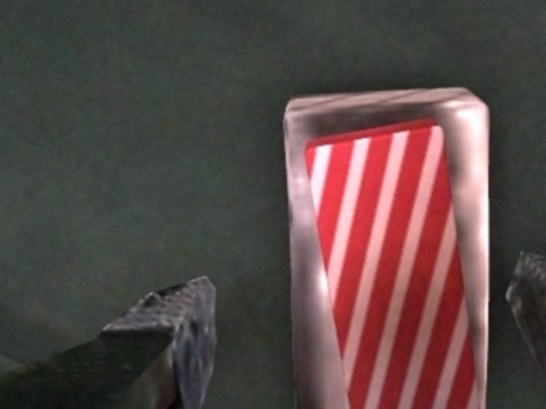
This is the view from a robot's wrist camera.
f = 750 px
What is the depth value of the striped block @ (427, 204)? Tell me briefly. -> 0.128 m or so.
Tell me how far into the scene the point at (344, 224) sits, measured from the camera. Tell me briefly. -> The point at (344, 224) sits about 0.130 m away.
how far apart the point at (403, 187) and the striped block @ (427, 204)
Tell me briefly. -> Somewhere around 0.005 m.
